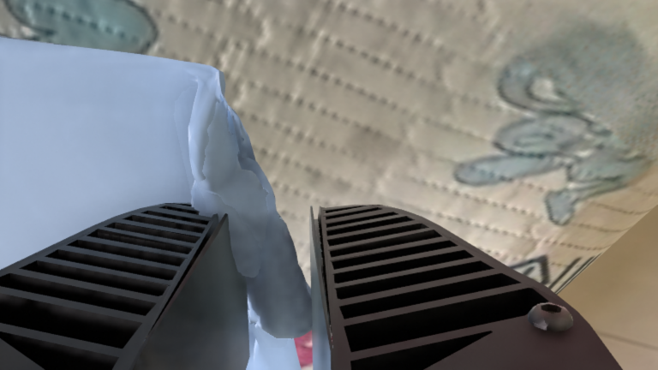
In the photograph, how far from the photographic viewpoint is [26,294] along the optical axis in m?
0.070

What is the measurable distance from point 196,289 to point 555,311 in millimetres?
36

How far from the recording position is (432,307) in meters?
0.067

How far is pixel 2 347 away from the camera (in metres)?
0.060

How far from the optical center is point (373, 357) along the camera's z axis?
0.194 feet

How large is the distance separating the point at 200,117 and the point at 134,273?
22 millimetres

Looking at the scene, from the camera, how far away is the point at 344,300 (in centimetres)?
6.9

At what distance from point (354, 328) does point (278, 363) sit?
0.064 metres

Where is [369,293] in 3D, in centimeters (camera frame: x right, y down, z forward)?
(0.4, 1.1, 7.3)

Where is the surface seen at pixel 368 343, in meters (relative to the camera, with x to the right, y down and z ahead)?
(0.004, 0.014, 0.066)

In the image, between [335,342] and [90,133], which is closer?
[335,342]

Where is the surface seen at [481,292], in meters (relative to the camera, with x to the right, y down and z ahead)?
(0.015, 0.010, 0.070)

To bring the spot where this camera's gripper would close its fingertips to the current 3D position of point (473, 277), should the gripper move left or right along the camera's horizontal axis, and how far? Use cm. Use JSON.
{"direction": "right", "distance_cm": 2.2}

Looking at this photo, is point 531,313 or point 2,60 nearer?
point 531,313

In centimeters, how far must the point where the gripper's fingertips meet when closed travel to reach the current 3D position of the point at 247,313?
0.7

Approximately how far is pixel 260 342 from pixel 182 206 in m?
0.037

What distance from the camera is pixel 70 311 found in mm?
67

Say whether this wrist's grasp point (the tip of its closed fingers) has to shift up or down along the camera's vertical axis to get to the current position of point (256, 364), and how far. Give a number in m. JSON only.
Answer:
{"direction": "down", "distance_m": 0.018}

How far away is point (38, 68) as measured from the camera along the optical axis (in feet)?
0.316

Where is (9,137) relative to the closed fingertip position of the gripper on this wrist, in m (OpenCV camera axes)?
(-0.039, -0.021, 0.000)

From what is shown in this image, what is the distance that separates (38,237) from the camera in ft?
0.399

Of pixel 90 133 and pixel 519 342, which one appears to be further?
pixel 90 133

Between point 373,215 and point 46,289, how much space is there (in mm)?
40

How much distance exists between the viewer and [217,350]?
0.086m
